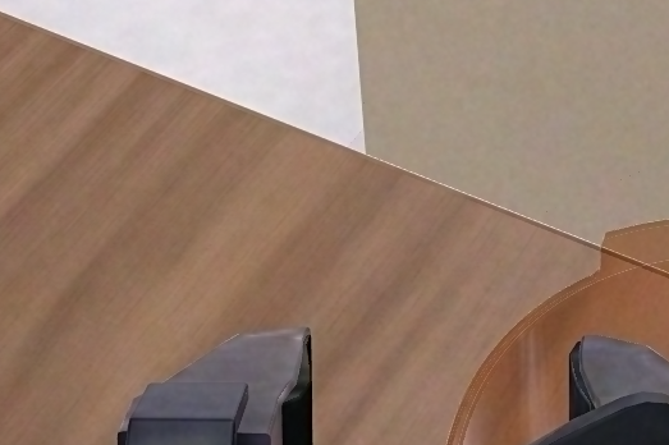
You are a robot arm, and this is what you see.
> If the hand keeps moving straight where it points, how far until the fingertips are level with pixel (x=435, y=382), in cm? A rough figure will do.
6 cm
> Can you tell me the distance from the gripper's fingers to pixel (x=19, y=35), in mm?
160 mm
